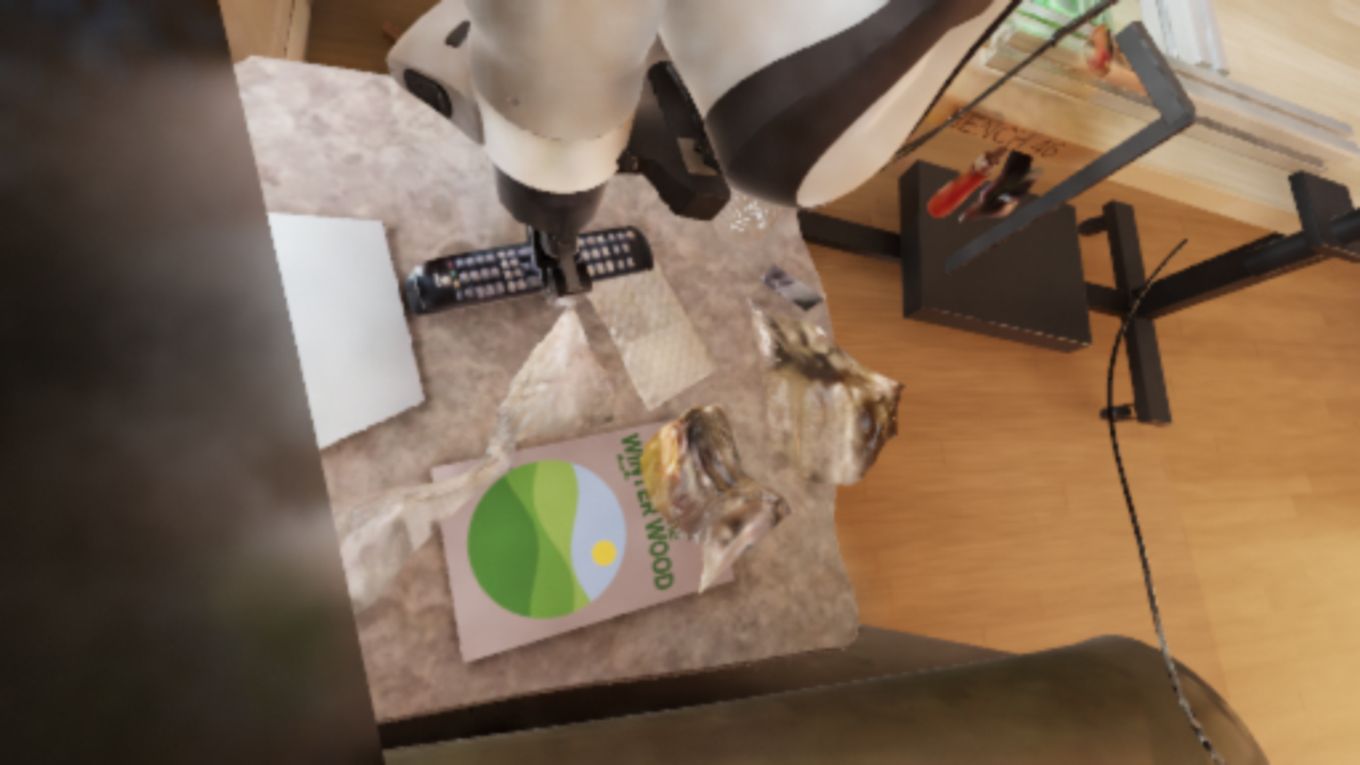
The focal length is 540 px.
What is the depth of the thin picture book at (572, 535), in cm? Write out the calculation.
True size ≈ 17.7 cm
Edge pixels: (446, 567), (661, 514)
Apparent size = √((661 - 446)² + (567 - 514)²) = 221 px
Distance from the camera = focal length × true size / apparent size = 540 × 17.7 / 221 = 43.2 cm
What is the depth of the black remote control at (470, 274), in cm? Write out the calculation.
True size ≈ 4.7 cm
Edge pixels: (466, 252), (476, 305)
Apparent size = √((476 - 466)² + (305 - 252)²) = 54 px
Distance from the camera = focal length × true size / apparent size = 540 × 4.7 / 54 = 47.0 cm
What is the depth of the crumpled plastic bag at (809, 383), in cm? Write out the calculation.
True size ≈ 12.0 cm
Edge pixels: (771, 440), (835, 345)
Apparent size = √((835 - 771)² + (440 - 345)²) = 115 px
Distance from the camera = focal length × true size / apparent size = 540 × 12.0 / 115 = 56.3 cm
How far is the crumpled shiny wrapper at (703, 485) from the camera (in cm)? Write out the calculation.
True size ≈ 12.3 cm
Edge pixels: (664, 425), (747, 552)
Apparent size = √((747 - 664)² + (552 - 425)²) = 152 px
Distance from the camera = focal length × true size / apparent size = 540 × 12.3 / 152 = 43.7 cm
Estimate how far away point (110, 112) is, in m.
0.187
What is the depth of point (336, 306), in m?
0.449
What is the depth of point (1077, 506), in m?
1.297
